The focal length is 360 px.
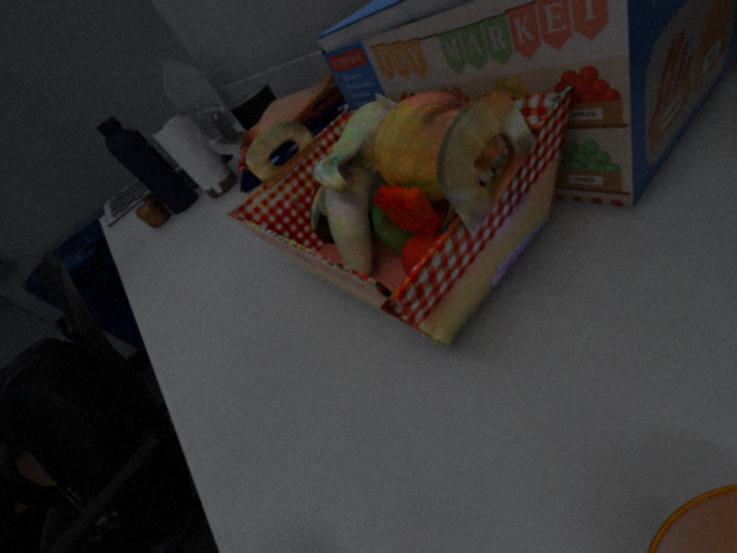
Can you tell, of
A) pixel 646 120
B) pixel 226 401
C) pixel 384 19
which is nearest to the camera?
pixel 646 120

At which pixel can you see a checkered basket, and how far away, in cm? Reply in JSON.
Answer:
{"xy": [494, 241], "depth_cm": 23.7}

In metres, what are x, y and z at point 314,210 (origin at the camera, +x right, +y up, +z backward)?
(-0.051, 0.063, -0.347)

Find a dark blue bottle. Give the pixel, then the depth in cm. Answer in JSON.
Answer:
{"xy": [159, 183], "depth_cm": 79.1}

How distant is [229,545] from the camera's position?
238mm

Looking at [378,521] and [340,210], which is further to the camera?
[340,210]

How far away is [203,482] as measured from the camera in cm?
28.4

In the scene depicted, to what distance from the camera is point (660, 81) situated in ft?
0.78

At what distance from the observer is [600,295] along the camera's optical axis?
23.4cm

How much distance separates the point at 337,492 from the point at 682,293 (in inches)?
9.40

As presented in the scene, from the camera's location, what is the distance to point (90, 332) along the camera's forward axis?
2.104 feet

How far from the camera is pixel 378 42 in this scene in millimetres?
315

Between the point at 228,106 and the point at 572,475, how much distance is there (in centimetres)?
159.5

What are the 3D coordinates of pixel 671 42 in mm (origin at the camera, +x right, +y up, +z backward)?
(195, 150, -233)

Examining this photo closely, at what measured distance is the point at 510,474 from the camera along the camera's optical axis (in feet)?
0.63

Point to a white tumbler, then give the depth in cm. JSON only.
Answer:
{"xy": [184, 150], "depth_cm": 71.2}

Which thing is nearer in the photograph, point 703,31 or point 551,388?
point 551,388

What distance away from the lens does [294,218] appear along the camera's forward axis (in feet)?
1.34

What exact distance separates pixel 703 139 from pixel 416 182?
226 mm

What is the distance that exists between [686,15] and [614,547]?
1.031ft
